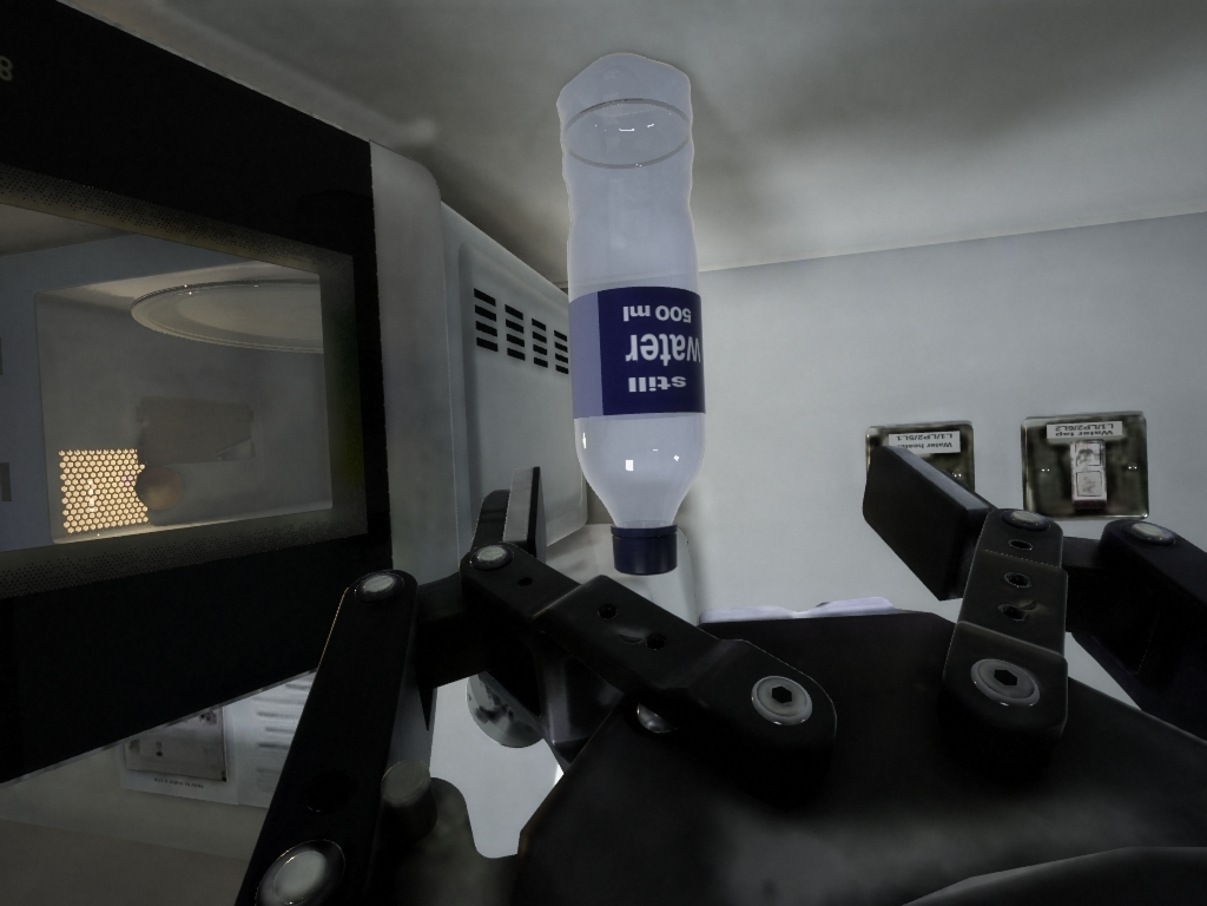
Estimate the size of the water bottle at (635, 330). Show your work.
True size ≈ 19.8 cm
Endpoints: (621, 53), (646, 528)
Apparent size = √((646 - 621)² + (528 - 53)²) = 476 px
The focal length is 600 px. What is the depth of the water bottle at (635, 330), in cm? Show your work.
Distance = focal length × true size / apparent size = 600 × 19.8 / 476 = 25.0 cm
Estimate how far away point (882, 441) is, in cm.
52.4
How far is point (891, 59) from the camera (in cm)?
26.2
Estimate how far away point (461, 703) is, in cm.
50.2
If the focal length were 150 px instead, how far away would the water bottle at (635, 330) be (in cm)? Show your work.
Distance = focal length × true size / apparent size = 150 × 19.8 / 476 = 6.2 cm
